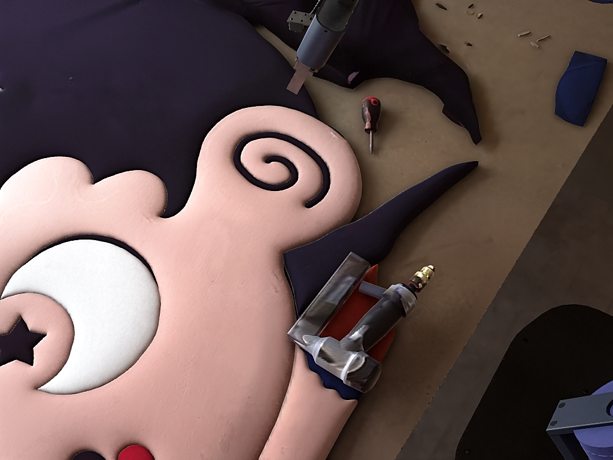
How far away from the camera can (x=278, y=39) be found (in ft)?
5.626

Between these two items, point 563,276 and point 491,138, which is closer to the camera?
point 491,138

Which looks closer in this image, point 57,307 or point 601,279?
point 57,307

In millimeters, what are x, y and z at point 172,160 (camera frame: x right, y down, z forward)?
(-218, -113, 1563)

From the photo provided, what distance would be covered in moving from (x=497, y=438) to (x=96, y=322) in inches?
36.66

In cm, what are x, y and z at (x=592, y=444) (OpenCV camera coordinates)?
(23.0, 17.2, 77.0)

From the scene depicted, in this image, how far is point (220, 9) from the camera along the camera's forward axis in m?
1.717

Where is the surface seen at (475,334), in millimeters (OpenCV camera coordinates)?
(443, 274, 2507)

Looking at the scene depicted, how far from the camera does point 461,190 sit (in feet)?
5.075

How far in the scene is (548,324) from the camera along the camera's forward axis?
6.826 ft

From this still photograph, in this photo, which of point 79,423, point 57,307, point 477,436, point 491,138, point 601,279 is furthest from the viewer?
point 601,279

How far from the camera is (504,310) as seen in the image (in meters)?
2.537

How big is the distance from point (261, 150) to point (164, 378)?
41.6 cm

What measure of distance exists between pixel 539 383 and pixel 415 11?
82.9 cm

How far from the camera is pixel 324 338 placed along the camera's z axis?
136.7cm

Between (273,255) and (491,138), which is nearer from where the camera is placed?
(273,255)

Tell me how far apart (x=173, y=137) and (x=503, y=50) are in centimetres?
59.8

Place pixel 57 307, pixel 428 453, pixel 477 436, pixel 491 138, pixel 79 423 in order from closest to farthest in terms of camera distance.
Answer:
pixel 79 423 < pixel 57 307 < pixel 491 138 < pixel 477 436 < pixel 428 453

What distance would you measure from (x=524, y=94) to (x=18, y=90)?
34.16 inches

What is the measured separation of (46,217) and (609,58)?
99.1 centimetres

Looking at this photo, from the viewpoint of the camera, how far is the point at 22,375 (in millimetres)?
1391

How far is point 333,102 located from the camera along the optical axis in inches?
64.62

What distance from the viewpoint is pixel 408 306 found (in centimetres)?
138.3
